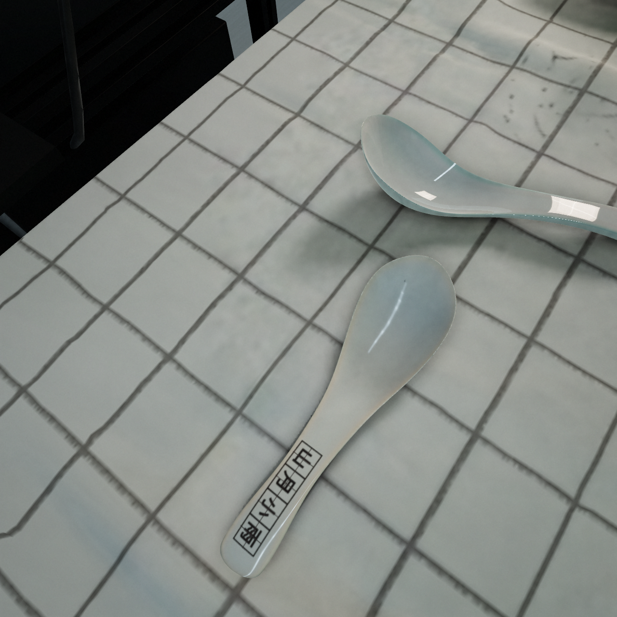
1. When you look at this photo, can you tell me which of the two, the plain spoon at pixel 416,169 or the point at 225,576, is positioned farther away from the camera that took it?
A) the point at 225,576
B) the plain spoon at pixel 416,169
B
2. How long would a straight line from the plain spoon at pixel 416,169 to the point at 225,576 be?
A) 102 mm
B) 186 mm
B
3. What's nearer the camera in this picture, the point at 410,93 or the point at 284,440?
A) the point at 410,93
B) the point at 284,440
B
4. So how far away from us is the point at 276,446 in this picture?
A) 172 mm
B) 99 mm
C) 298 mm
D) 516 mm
A
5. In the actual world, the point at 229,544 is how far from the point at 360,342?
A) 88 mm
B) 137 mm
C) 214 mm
A
